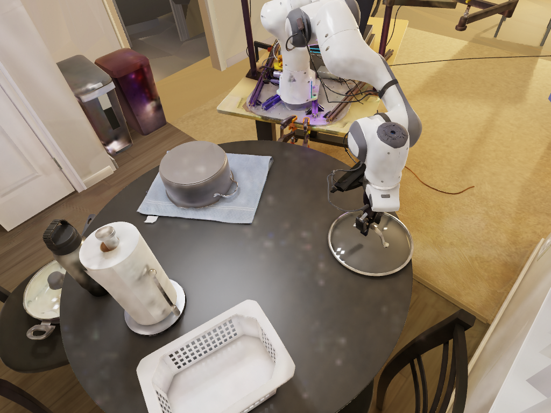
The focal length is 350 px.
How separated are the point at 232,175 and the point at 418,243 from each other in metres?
1.19

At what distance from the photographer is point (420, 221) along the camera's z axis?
2017 mm

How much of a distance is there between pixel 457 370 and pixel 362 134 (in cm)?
55.0

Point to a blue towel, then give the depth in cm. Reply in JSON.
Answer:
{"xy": [242, 202], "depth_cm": 119.9}

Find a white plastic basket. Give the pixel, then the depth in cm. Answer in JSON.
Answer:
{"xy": [238, 380], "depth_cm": 82.1}

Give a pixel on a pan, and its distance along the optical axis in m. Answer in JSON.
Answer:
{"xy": [47, 326], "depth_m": 1.165}

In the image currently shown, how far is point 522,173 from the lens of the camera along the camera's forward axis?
7.256ft

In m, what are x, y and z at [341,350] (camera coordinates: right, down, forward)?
(0.163, 0.357, 0.853)

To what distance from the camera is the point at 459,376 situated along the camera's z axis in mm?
690

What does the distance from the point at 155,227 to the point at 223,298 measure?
372 mm

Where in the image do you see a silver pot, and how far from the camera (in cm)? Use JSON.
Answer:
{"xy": [196, 176], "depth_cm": 114.4}

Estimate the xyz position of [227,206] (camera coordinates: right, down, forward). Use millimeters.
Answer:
(-165, -1, 1195)

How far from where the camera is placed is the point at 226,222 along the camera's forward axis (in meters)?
1.15

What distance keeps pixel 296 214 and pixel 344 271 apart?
0.26m

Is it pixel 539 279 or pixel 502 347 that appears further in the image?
pixel 539 279

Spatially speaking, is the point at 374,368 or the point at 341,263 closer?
the point at 374,368

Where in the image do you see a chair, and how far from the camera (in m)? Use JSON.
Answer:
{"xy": [410, 351], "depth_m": 0.935}

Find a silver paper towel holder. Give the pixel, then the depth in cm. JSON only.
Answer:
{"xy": [180, 292], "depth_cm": 97.4}

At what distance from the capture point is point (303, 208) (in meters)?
1.17

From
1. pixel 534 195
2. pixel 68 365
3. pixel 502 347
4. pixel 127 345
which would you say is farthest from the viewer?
pixel 534 195

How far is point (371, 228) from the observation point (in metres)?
1.00

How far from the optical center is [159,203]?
1.23 meters

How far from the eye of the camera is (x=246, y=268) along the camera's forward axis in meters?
1.03
